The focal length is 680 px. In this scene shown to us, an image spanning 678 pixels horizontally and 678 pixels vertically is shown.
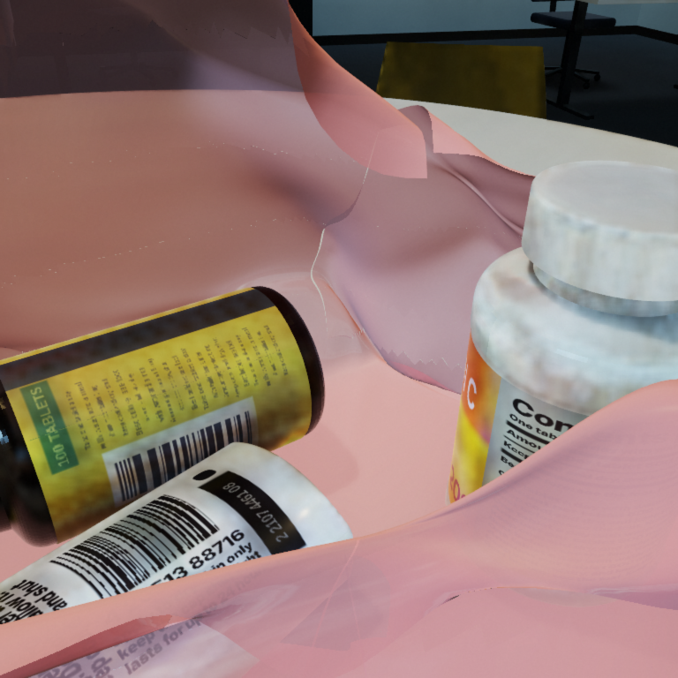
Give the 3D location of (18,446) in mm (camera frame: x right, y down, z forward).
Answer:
(-70, 23, 149)

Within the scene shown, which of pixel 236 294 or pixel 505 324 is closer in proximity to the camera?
pixel 505 324

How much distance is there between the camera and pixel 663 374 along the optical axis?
12.3 cm

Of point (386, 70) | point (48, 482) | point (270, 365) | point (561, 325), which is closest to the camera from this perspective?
point (561, 325)

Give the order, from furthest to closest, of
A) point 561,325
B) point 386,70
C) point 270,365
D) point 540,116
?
point 540,116 → point 386,70 → point 270,365 → point 561,325

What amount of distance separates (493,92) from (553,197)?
1490 millimetres

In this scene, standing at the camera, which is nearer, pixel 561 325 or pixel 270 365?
pixel 561 325

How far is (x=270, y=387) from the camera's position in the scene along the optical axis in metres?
0.178

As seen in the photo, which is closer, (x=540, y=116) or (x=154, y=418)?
(x=154, y=418)

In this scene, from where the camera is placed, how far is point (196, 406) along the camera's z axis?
16.8cm

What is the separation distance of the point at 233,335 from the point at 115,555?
0.062 metres

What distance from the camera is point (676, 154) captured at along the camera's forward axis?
1.505 ft

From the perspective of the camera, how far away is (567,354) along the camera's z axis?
127mm

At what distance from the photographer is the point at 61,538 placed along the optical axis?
163 millimetres

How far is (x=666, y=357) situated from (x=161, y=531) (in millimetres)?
105

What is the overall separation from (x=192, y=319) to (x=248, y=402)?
2.7 cm

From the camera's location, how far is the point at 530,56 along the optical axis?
4.860 feet

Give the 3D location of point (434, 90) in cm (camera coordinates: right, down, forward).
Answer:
(20.5, -53.1, 145.6)

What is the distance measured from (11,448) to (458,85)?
147.7 centimetres

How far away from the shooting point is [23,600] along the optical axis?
130mm

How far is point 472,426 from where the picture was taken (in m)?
0.155

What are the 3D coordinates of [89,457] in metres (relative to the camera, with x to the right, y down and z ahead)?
(-0.057, 0.027, 0.155)
